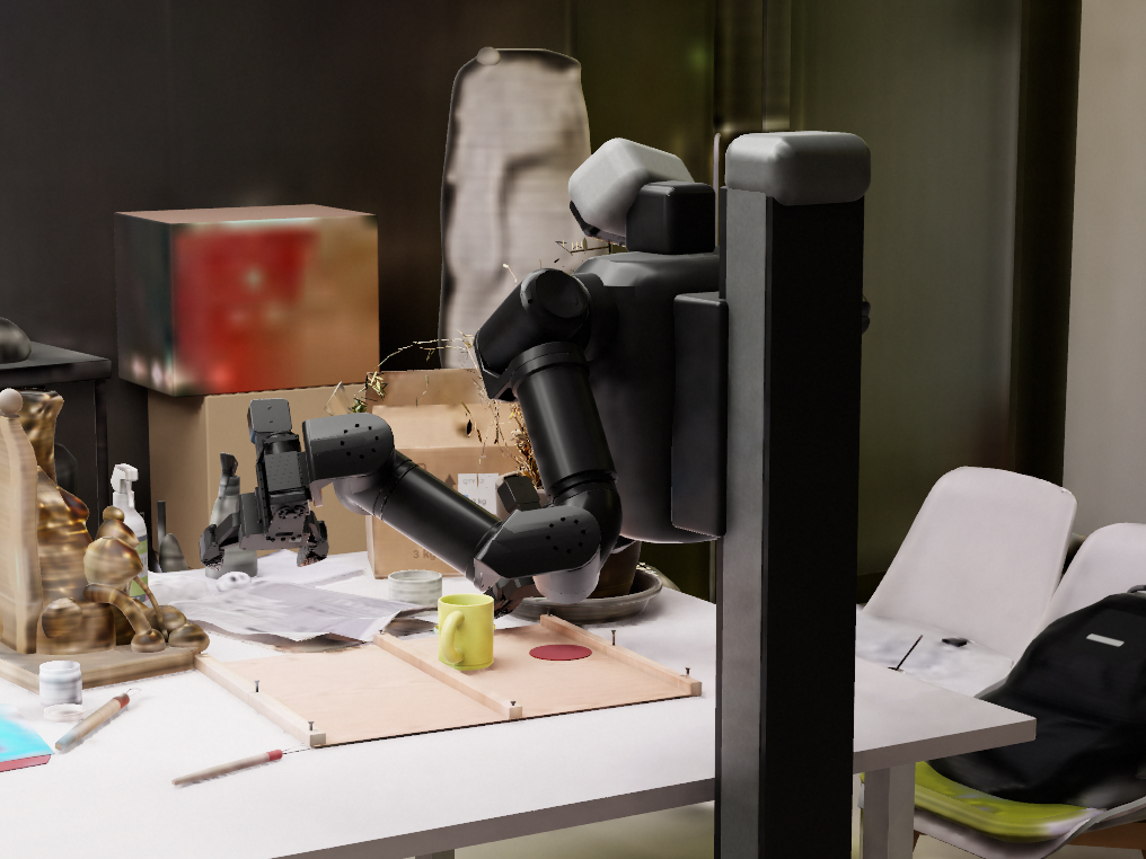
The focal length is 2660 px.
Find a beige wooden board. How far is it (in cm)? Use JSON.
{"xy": [336, 693], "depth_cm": 362.9}
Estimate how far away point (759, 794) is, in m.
3.136
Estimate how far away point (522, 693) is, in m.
3.633
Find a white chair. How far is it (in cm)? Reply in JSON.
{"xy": [944, 576], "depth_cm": 490.5}
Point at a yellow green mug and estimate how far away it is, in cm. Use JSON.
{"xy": [457, 629], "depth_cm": 373.6}
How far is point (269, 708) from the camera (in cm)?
350.3
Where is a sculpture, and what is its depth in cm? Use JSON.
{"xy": [23, 605], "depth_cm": 373.6}
